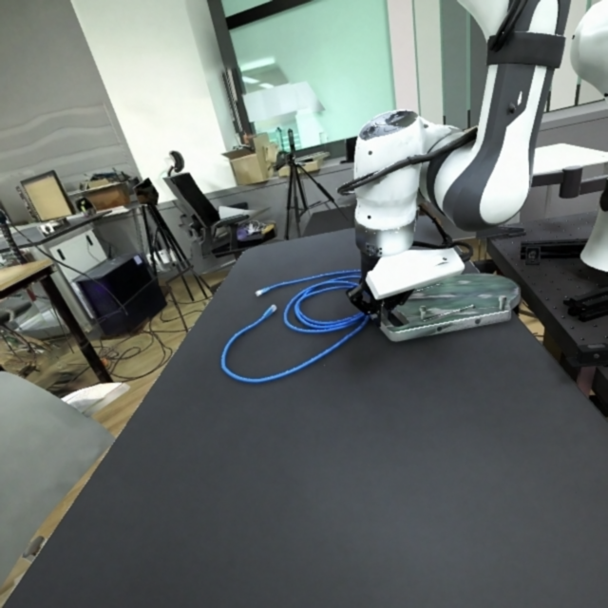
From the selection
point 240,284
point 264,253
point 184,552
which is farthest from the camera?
point 264,253

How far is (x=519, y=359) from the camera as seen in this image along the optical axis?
524 millimetres

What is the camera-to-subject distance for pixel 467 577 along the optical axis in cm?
31.0

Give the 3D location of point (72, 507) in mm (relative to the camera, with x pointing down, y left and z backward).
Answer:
(276, 313, -470)

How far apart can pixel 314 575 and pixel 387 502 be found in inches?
4.07

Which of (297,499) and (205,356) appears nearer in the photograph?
(297,499)

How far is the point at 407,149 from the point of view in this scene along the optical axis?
0.418m

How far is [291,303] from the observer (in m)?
0.843

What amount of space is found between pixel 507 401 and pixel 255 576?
0.370 metres

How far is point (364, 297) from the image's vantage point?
0.797 m

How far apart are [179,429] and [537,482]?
0.485 metres

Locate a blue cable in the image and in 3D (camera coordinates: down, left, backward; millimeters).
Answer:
(356, 319), at (32, -107, -703)

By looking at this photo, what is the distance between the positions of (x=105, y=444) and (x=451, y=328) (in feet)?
2.733

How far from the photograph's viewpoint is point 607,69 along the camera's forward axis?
487 millimetres

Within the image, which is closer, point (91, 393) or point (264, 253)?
point (91, 393)

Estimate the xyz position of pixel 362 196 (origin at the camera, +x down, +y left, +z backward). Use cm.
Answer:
(-14.6, -7.9, -47.0)

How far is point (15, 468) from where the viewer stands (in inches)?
27.10

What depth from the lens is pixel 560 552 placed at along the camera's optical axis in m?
0.310
